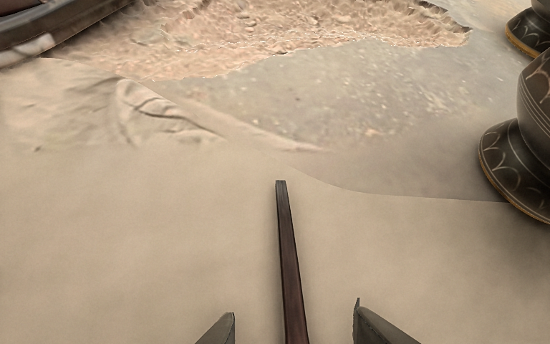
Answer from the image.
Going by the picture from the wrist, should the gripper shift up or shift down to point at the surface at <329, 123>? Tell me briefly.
Up, as the camera sees it.

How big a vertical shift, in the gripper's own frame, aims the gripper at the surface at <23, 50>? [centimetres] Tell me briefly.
Approximately 10.7 cm up.

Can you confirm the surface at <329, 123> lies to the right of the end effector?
yep

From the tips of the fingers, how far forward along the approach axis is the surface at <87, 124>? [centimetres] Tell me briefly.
7.4 cm.

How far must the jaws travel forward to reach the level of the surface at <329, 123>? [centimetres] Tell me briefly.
10.0 cm in the pointing direction.

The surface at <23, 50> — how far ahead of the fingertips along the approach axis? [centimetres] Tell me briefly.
About 9.7 cm.

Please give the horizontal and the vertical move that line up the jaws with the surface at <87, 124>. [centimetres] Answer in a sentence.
10.9 cm left and 6.3 cm up should do it.

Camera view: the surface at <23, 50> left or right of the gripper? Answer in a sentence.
It's left for the surface at <23, 50>.

